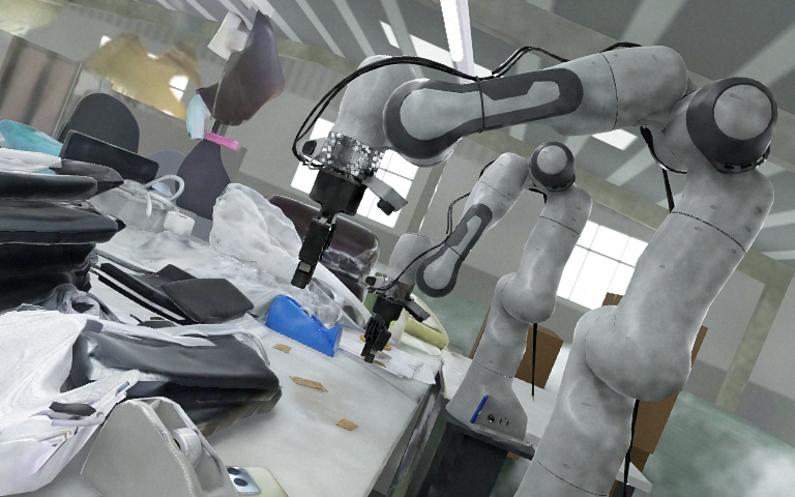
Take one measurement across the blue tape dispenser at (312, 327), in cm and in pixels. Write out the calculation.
Real span: about 20.9 cm
Edges: (270, 309), (340, 340)
Span in pixels = sqrt((340 - 270)^2 + (340 - 309)^2) = 77 px
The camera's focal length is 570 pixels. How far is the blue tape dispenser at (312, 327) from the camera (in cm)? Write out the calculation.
Depth = focal length * real span / span in pixels = 570 * 20.9 / 77 = 154.7 cm
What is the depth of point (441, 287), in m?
1.346
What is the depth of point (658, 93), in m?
0.757
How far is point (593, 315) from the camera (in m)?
0.834
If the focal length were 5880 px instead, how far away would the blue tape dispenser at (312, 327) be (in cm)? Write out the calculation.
Depth = focal length * real span / span in pixels = 5880 * 20.9 / 77 = 1596.0 cm
